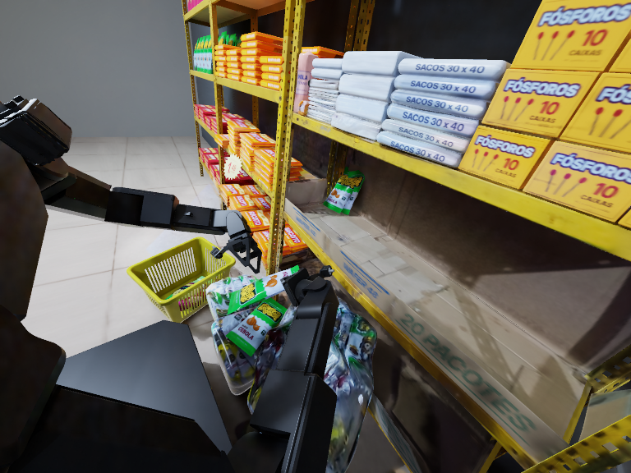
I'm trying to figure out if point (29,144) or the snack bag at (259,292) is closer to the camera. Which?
Point (29,144).
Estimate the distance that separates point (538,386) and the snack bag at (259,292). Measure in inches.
25.6 inches.
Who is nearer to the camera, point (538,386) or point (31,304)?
Point (538,386).
